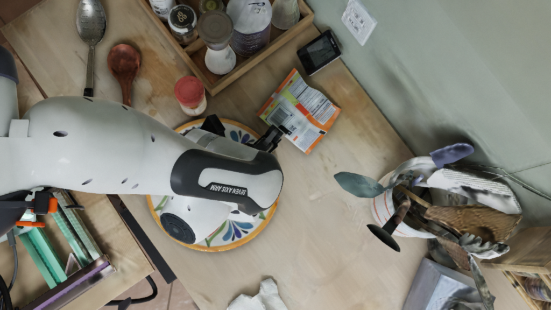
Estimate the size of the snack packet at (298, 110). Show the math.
Physical span ≈ 13.3 cm
Edges: (275, 91), (326, 133)
Span in pixels = √((326 − 275)² + (133 − 91)²) = 66 px
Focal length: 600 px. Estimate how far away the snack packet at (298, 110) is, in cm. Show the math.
Depth = focal length × physical span / span in pixels = 600 × 13.3 / 66 = 120.9 cm
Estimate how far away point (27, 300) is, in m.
1.215
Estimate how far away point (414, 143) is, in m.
1.209
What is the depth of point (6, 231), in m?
0.616
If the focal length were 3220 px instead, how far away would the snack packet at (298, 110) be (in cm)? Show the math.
Depth = focal length × physical span / span in pixels = 3220 × 13.3 / 66 = 648.9 cm
